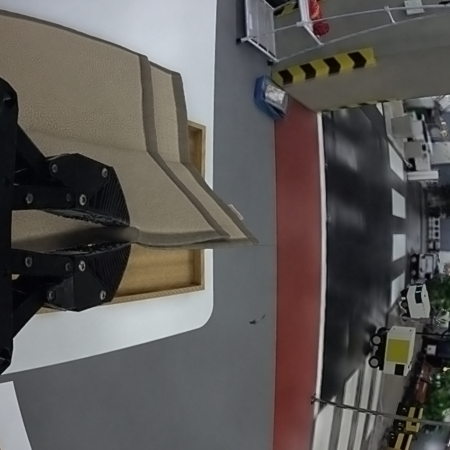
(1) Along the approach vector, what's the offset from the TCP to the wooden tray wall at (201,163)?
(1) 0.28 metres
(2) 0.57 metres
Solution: 1
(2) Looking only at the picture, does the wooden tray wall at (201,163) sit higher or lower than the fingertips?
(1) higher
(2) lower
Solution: 1
